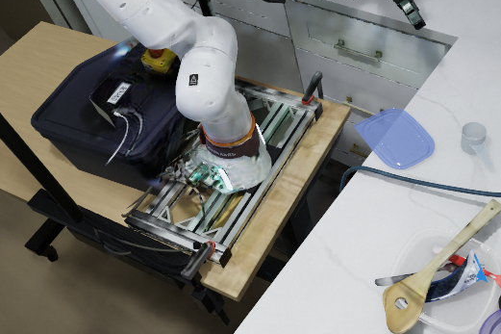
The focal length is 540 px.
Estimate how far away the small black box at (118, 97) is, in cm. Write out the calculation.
Physical size ~ 12.8 cm
Edge pixels: (102, 115), (139, 75)
Size in the image = sqrt((139 - 102)**2 + (115 - 75)**2) = 54 px
Depth = focal length * physical size / size in the image = 540 * 12.8 / 54 = 128.0 cm
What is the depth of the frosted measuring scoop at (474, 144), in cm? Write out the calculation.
Physical size ~ 4.5 cm
Edge pixels: (461, 148), (484, 143)
Size in the image = sqrt((484 - 461)**2 + (148 - 143)**2) = 24 px
Depth = focal length * physical size / size in the image = 540 * 4.5 / 24 = 101.2 cm
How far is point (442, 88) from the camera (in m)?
1.210
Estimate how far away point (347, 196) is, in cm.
105.9
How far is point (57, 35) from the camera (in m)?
1.873
